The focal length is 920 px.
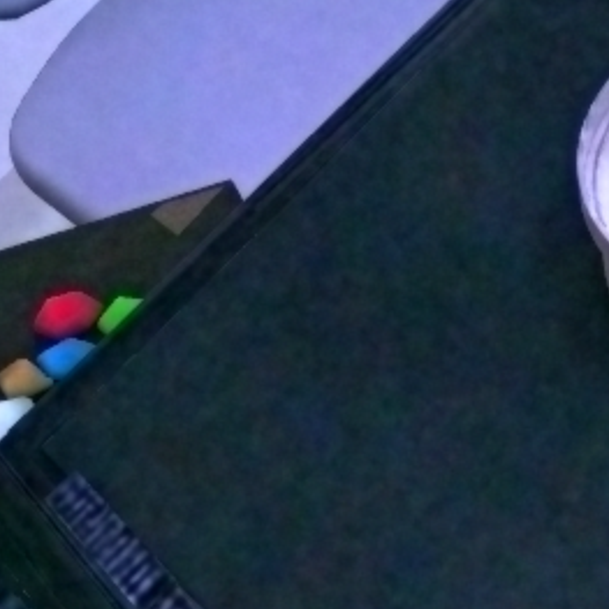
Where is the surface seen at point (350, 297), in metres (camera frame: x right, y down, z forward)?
(0.017, -0.002, 0.350)

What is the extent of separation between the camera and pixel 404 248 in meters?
0.355

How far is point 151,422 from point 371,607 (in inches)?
4.55

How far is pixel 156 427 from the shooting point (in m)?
0.344

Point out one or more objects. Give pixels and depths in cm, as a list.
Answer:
- red faceted toy (72, 313): 51.2 cm

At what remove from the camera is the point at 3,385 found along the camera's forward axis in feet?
1.637

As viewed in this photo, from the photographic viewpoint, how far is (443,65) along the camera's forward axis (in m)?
0.405

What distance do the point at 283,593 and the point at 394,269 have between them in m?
0.129

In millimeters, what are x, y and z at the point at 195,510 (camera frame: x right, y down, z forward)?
(-38, 73, 317)

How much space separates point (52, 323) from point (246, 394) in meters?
0.213

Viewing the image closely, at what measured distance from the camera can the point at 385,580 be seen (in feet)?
0.920

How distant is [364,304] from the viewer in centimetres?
34.6

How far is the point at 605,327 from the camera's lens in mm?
308

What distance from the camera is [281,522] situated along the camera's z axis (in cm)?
30.4
